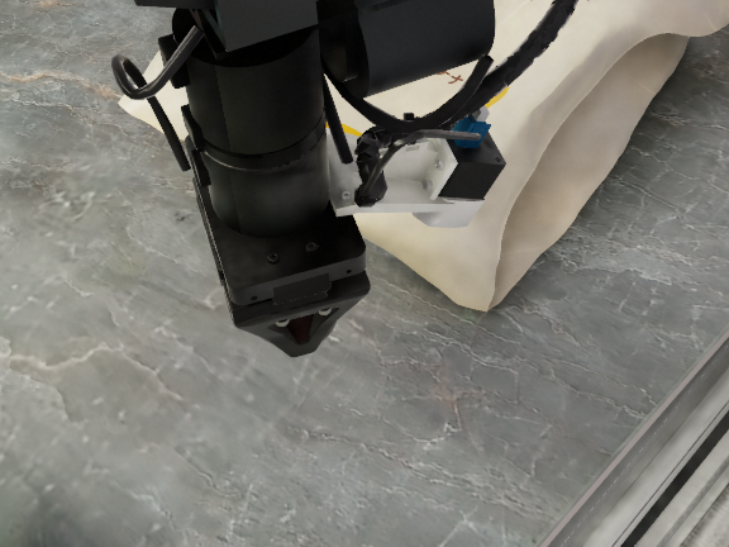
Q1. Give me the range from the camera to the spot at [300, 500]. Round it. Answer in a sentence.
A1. It's about 57 centimetres away.

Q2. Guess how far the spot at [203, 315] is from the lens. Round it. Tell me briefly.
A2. 66 centimetres from the camera.

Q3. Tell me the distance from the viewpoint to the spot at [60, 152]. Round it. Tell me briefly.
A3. About 79 centimetres.

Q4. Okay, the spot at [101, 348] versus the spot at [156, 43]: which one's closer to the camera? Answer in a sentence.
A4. That's the spot at [101, 348].

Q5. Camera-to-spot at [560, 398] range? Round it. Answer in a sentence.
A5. It's 59 centimetres away.

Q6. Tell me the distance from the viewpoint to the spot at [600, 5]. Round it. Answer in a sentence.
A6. I'd estimate 66 centimetres.

